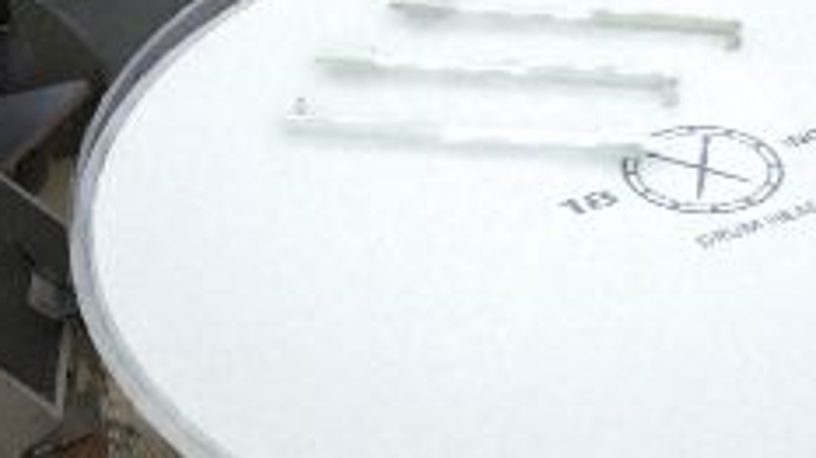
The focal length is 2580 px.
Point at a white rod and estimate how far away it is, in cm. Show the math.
Location: (635, 141)
Opposite edges: (283, 116), (664, 141)
Apparent size = sqrt((664 - 283)^2 + (141 - 116)^2) = 382 px
Real size ≈ 14.8 cm
Distance from the camera = focal length * real size / apparent size = 2580 * 14.8 / 382 = 100.0 cm
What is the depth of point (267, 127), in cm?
100.8
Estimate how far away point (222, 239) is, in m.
0.94
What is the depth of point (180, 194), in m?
0.96
